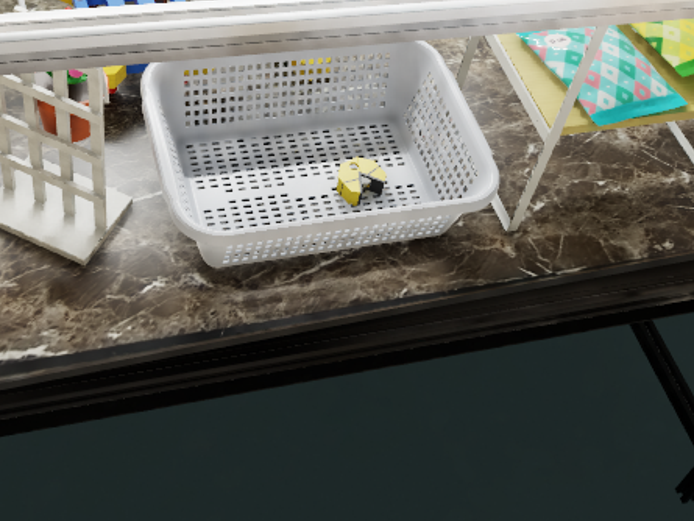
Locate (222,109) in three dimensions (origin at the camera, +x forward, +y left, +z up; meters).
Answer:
(1.307, 0.151, 0.182)

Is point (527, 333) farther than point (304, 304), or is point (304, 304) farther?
point (527, 333)

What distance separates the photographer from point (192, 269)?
1158 millimetres

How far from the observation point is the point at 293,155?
1.27 meters

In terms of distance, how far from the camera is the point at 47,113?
106.5 centimetres

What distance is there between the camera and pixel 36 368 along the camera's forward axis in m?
1.06

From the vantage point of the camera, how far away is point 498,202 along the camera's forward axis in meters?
1.28

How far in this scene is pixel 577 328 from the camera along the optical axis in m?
1.29

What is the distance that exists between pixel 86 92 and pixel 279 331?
31.1cm

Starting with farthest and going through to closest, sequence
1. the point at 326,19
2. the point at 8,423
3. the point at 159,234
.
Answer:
the point at 159,234 → the point at 8,423 → the point at 326,19

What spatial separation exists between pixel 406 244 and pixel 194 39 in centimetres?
50.8

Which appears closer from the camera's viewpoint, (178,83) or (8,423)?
(8,423)

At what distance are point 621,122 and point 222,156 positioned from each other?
447 mm

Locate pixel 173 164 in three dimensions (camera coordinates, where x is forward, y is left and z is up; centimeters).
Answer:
(111.6, 17.8, 9.9)

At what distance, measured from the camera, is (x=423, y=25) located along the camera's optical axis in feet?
2.69

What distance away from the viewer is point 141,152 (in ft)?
4.09

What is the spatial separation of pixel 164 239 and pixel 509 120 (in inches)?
18.57
